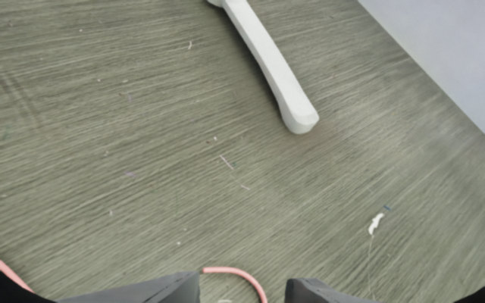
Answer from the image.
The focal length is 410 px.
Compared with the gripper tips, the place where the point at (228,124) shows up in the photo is higher.
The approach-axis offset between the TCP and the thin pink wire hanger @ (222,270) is 0.129 m.
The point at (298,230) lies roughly 0.240 m from the fingertips.
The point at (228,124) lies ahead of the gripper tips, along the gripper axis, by 0.257 m.
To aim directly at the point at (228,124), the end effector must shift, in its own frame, down.
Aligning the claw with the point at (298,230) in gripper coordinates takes 0.046 m to the right and 0.147 m down.
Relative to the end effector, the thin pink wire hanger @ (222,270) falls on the left.
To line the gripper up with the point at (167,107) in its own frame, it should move 0.065 m to the left and 0.065 m down.
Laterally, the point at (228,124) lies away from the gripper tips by 0.013 m to the left.
